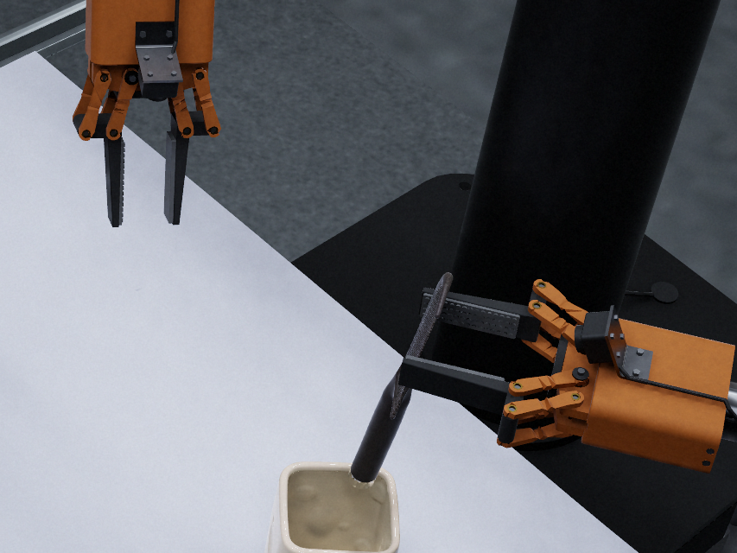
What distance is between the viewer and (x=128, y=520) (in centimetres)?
165.5

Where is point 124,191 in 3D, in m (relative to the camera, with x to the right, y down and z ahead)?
(-0.205, -0.072, 1.891)

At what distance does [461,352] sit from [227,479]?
401 mm

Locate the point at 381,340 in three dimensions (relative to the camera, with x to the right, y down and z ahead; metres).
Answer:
(0.010, 0.052, 1.813)

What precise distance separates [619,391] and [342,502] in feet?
0.991

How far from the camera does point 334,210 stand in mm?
2827

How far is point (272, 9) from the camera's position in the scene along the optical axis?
10.119 feet

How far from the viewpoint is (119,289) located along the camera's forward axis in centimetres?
181.5

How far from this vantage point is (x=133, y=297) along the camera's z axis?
1811 millimetres

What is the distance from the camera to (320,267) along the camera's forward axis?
219.0cm

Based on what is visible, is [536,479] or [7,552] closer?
[7,552]

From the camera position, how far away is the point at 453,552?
167.4cm

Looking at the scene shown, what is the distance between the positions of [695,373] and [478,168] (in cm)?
57.7

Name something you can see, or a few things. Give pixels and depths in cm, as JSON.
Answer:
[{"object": "black comb", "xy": [369, 452], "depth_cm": 150.1}]

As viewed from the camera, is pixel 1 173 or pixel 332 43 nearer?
pixel 1 173

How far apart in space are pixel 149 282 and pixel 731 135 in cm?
139.7

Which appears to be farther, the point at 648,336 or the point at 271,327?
the point at 271,327

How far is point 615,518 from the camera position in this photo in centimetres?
202.4
